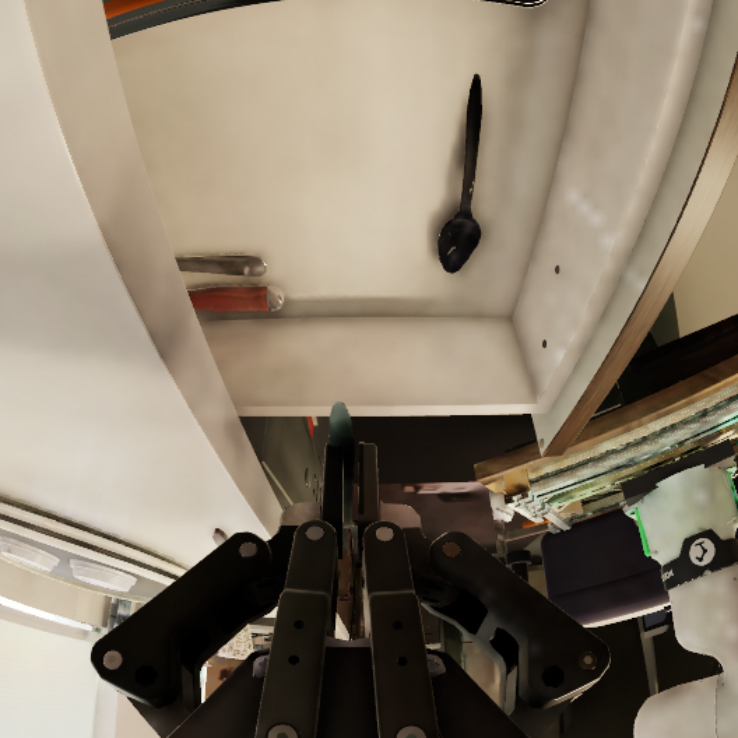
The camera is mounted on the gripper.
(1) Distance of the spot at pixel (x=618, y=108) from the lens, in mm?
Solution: 159
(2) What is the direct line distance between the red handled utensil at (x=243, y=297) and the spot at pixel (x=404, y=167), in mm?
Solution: 153
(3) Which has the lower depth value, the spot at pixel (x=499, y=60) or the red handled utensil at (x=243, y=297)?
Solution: spot at pixel (x=499, y=60)
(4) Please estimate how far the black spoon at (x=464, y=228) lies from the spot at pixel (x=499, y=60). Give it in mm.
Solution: 116
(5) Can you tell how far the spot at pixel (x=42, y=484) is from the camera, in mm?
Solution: 266
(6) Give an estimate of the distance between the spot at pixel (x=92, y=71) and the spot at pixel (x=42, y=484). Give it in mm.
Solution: 315
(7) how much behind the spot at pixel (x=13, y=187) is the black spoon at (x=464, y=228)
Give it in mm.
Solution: 187
